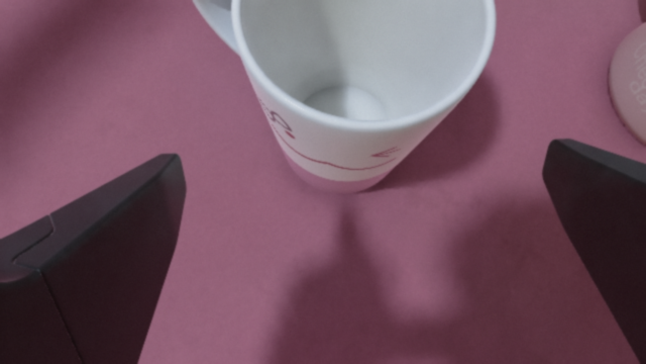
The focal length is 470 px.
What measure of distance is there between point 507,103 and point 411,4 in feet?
0.342

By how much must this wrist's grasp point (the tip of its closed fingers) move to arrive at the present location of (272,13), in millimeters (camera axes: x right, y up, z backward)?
(-29, 59, -61)

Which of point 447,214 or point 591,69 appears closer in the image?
point 447,214

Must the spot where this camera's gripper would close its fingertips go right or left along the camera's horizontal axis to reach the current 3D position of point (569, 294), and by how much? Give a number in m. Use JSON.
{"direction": "right", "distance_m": 0.111}

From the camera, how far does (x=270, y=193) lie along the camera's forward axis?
0.783ft

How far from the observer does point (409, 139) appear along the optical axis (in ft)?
0.487

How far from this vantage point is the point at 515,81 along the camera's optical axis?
0.263 metres

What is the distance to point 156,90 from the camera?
0.249 meters

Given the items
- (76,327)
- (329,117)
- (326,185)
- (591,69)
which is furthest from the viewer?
(591,69)

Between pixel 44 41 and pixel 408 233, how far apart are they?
217mm

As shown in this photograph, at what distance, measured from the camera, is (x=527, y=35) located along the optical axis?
27.3cm

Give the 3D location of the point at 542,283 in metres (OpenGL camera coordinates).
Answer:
(0.107, -0.050, -0.231)

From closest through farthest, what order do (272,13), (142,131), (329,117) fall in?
(329,117) < (272,13) < (142,131)

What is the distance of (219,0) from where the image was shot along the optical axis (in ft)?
0.626

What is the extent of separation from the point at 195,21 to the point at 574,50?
0.705 feet

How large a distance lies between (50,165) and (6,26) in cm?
8.5

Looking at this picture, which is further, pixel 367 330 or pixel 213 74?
pixel 213 74

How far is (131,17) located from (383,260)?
0.613 feet

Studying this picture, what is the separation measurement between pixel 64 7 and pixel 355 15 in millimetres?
167

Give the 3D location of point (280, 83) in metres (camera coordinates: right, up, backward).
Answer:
(-0.019, 0.044, -0.212)

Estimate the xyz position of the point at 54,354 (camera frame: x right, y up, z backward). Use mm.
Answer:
(-37, -24, -65)

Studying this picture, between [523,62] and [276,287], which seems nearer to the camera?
[276,287]

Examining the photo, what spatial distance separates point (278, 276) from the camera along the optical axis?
226mm

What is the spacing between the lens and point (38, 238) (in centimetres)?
7.0

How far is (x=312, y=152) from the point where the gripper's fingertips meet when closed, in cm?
5.5

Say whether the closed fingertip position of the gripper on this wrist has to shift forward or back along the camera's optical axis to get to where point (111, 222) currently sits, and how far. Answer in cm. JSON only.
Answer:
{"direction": "back", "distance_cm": 3.5}

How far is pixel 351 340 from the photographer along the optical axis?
21.9cm
